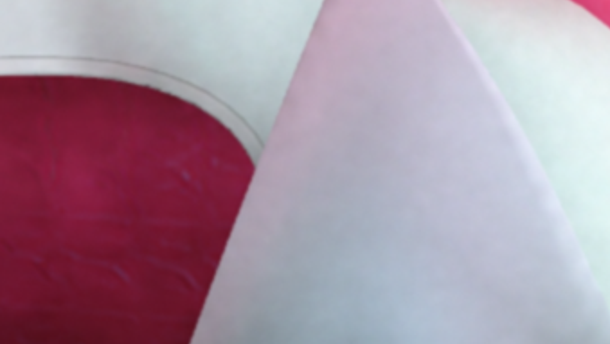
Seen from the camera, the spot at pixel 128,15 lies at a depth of 13.8 cm.
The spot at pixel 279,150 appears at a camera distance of 9.6 cm.
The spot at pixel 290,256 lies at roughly 10.2 cm from the camera.
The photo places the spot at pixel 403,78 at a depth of 9.0 cm.
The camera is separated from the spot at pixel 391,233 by 9.9 cm.
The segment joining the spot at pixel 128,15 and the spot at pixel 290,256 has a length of 5.6 cm.
